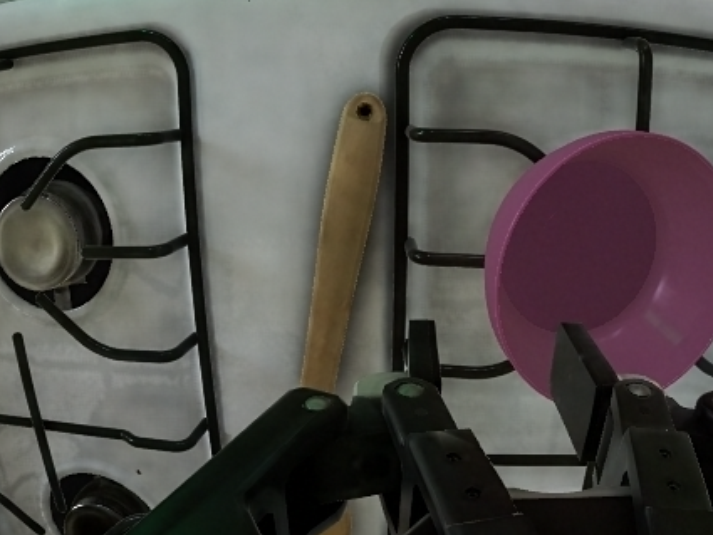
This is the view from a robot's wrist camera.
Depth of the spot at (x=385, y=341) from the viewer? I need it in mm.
About 338 mm.
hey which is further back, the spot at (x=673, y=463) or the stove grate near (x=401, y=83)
The stove grate near (x=401, y=83).
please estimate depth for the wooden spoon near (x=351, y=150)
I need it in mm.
About 294 mm.
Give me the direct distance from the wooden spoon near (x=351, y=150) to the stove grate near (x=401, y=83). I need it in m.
About 0.042 m.
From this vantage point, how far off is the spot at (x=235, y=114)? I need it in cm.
About 31.0 cm.
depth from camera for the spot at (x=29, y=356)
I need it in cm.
About 39.5 cm.
